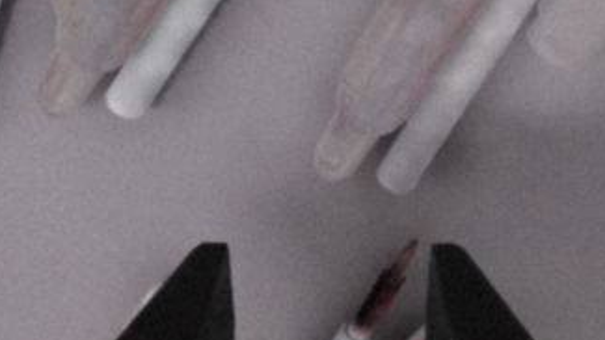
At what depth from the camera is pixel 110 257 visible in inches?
7.24

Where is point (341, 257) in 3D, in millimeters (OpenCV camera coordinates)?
(6, 14, 182)

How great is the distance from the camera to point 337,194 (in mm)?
174

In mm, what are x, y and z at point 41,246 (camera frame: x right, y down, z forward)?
(-42, 12, 183)

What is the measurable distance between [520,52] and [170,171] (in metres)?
0.056

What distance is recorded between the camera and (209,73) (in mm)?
161

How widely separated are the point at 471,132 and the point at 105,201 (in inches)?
2.28

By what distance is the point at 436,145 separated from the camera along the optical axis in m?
0.161

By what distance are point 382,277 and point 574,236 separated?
0.031 metres

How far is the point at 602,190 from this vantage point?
0.565 ft

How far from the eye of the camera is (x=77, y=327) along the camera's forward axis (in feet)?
0.637

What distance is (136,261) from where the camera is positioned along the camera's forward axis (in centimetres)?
18.4

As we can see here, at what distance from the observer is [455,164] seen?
0.170 metres

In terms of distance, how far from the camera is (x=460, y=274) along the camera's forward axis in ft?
0.336

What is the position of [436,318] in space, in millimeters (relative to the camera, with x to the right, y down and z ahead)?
(12, 14, 104)
